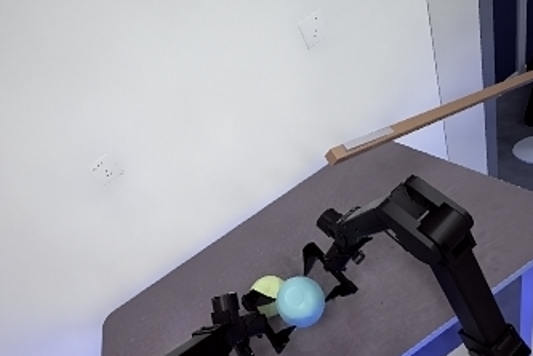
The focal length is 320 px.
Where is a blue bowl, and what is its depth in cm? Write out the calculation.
Location: (293, 303)
Edges: (300, 277), (300, 327)
Size in the image = 327 − 277 = 50 px
Actual size ≈ 12.5 cm
Depth = focal length × actual size / size in the image = 320 × 12.5 / 50 = 80.0 cm
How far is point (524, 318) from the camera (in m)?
1.087
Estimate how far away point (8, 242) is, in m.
1.096
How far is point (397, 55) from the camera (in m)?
1.311
